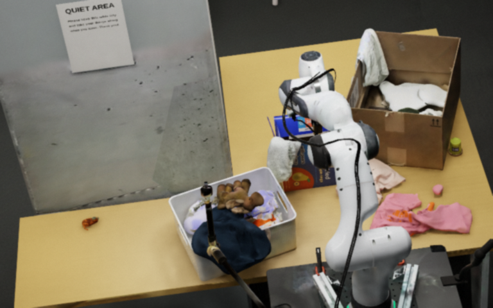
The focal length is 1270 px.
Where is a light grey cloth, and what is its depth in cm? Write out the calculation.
Position in the image: (282, 152)
Edge pixels: (267, 155), (293, 163)
Span in the image = √((293 − 267)² + (163 − 155)²) = 27 px
True span ≈ 9.8 cm
Depth = focal length × true span ÷ span in the image = 1270 × 9.8 ÷ 27 = 461.0 cm
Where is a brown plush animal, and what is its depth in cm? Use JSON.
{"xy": [248, 205], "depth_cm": 428.3}
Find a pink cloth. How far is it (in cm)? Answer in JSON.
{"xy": [391, 206], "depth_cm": 451.3}
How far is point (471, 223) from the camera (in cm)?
441.2
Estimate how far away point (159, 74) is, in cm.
430.6
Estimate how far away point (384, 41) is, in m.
4.876
